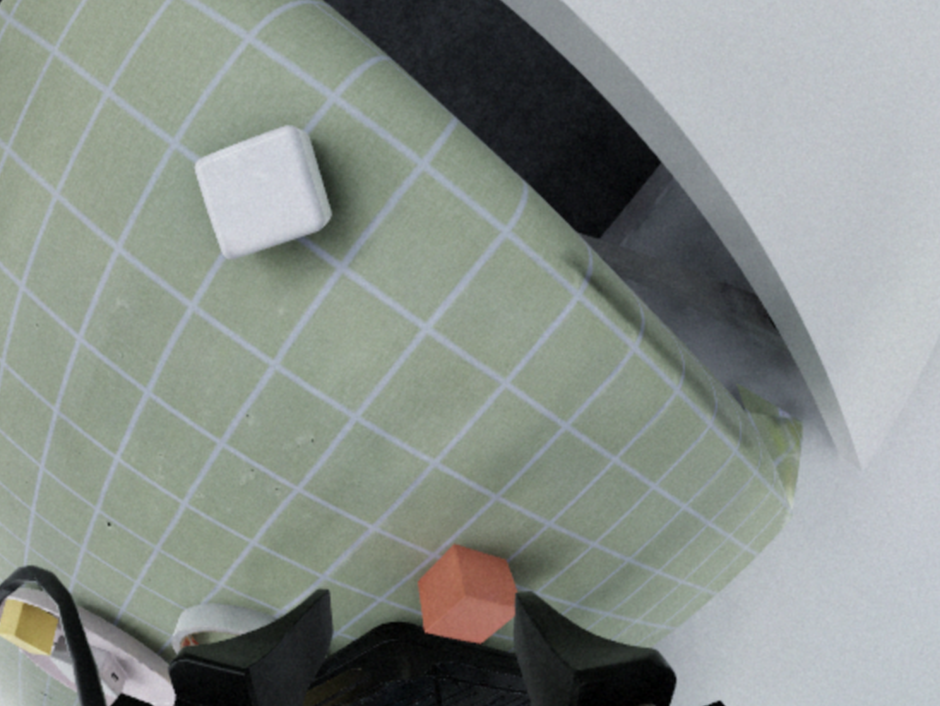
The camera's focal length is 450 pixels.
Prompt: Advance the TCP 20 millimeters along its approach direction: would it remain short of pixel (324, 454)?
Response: Yes

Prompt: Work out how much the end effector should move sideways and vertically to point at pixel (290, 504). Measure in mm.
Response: 62 millimeters to the left, 23 millimeters up

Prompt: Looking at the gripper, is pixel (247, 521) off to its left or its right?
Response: Left

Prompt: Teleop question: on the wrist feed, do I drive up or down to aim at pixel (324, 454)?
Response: Up

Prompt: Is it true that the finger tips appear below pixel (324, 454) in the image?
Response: Yes

